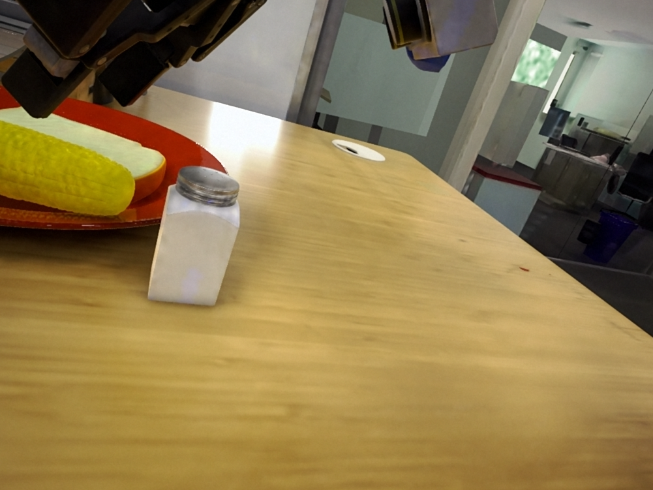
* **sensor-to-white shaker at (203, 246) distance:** 221 millimeters
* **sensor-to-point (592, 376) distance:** 302 millimeters
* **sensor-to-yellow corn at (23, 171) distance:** 235 millimeters
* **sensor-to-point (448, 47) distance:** 151 millimeters
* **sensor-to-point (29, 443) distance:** 146 millimeters
